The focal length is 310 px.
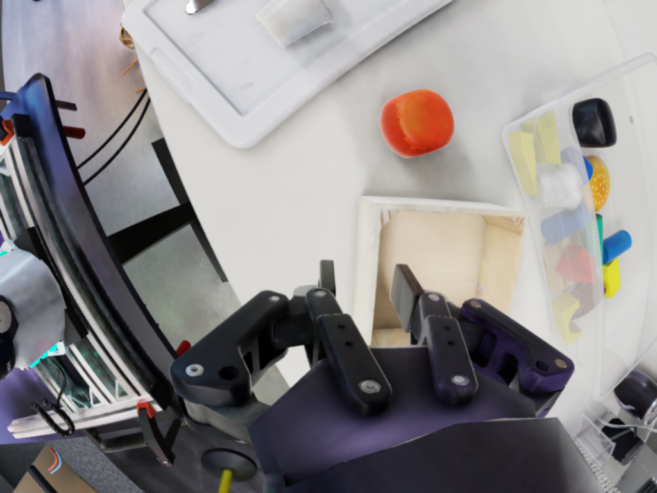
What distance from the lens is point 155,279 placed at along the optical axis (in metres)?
1.140

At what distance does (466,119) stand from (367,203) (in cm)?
13.6

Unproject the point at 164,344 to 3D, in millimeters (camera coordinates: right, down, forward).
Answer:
(-238, 142, 390)

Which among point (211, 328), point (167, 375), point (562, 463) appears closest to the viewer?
point (562, 463)

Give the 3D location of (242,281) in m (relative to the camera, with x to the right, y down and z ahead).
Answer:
(-0.079, 0.032, 0.275)

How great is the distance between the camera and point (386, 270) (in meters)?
0.277

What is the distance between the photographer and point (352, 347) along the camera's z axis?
0.283ft

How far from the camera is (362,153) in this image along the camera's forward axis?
256 millimetres

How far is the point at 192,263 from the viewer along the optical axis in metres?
1.137

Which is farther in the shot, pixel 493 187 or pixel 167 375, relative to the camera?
pixel 167 375

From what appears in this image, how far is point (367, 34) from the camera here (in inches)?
8.49

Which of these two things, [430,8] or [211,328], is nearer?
[430,8]

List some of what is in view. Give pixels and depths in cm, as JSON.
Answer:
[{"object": "small white container", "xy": [289, 29], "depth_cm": 18.6}, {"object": "blue cylinder", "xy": [609, 244], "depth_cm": 27.2}]

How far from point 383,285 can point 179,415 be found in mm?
418

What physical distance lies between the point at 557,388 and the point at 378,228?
0.149 m

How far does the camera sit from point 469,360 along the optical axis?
0.271 feet

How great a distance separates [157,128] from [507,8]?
116.0 cm

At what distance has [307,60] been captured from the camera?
0.223 meters
